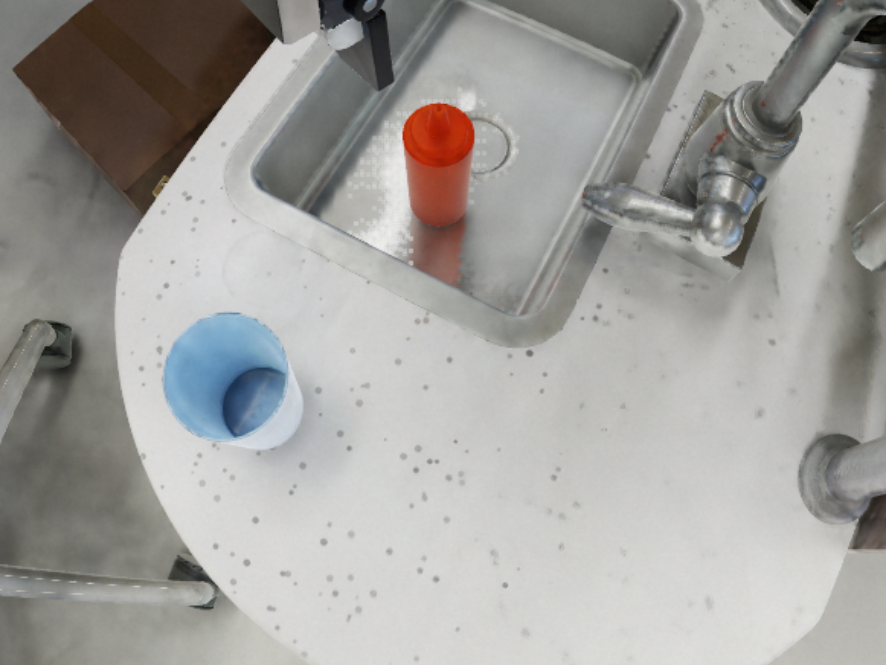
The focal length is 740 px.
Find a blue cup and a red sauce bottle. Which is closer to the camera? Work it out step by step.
Blue cup: at (234, 398), depth ≈ 32.2 cm
Red sauce bottle: at (444, 195), depth ≈ 38.2 cm
Compare the depths: 32.2 < 38.2
Closer: blue cup
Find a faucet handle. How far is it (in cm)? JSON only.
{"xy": [723, 223], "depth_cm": 29.9}
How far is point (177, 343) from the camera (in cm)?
26.5
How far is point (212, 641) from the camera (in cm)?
78.9
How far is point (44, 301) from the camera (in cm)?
91.7
